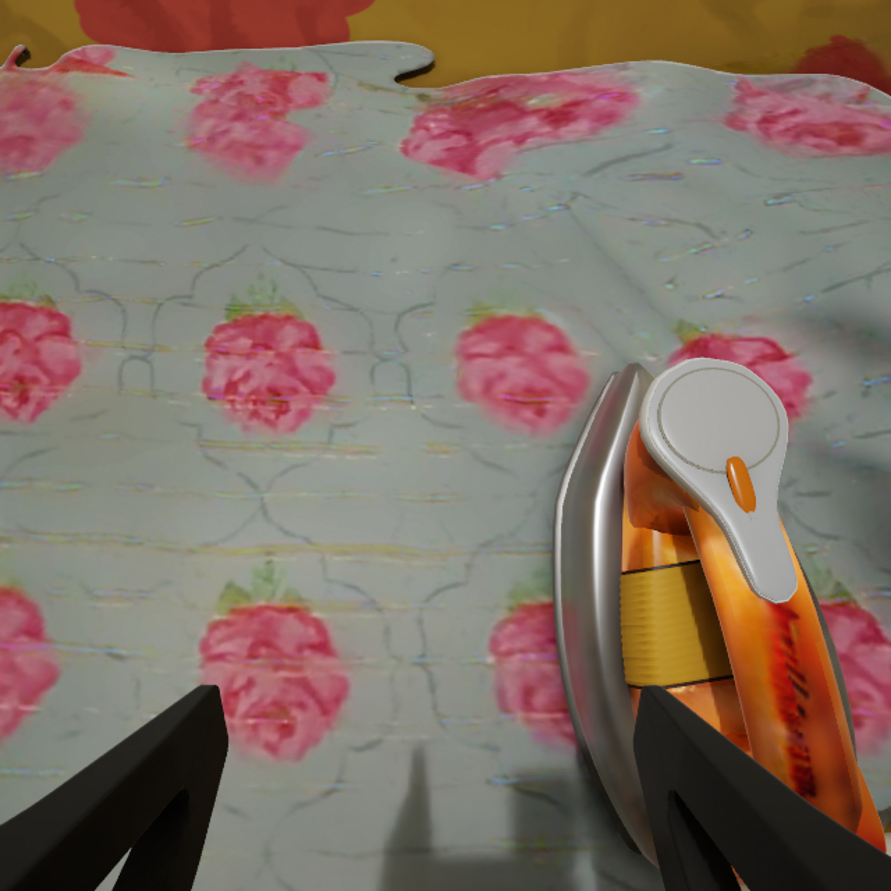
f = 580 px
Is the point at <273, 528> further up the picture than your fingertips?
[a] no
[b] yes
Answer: [b] yes
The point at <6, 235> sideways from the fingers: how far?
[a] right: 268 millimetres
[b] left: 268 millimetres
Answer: [b] left: 268 millimetres
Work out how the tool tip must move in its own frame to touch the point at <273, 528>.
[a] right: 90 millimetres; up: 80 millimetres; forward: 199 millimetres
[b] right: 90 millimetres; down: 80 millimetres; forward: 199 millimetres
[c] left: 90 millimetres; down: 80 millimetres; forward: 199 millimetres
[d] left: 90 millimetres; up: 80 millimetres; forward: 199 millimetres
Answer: [c] left: 90 millimetres; down: 80 millimetres; forward: 199 millimetres
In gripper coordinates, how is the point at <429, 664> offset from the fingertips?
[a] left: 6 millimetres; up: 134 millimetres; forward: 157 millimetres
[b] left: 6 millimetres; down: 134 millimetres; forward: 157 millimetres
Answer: [b] left: 6 millimetres; down: 134 millimetres; forward: 157 millimetres
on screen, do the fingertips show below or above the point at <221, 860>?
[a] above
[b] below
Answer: [a] above
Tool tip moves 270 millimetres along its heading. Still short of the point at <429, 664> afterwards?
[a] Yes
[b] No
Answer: [b] No
